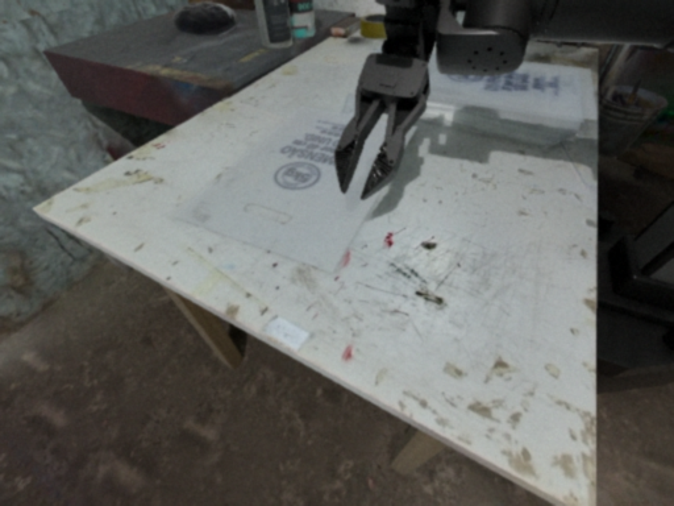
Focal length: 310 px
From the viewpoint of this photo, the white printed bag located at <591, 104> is 60.3 centimetres away.
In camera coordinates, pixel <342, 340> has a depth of 33.6 centimetres.
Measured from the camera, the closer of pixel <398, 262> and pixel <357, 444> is pixel <398, 262>.
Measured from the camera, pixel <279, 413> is 97.5 centimetres away.
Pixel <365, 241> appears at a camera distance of 43.1 centimetres.
